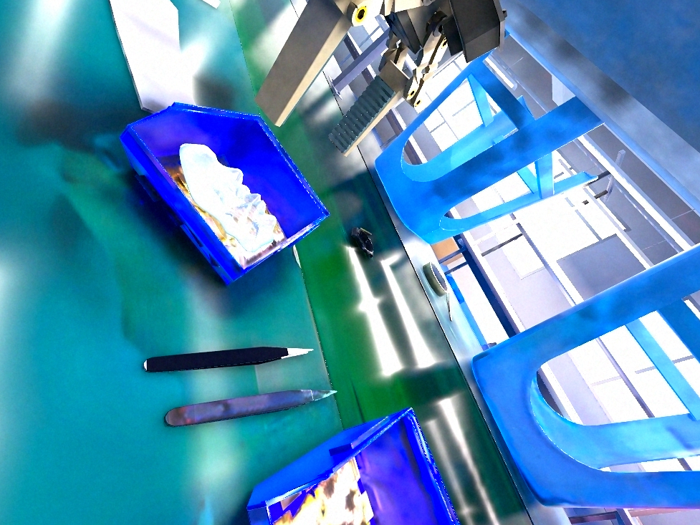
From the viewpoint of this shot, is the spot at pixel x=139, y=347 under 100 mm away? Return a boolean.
false
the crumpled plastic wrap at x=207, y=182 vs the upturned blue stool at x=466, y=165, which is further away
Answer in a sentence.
The farther one is the upturned blue stool.
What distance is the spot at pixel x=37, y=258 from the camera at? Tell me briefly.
Maybe 137 mm.
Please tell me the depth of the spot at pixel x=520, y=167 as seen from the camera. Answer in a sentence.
The depth is 662 mm.
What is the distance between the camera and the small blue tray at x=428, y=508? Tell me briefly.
Roughly 202 mm.
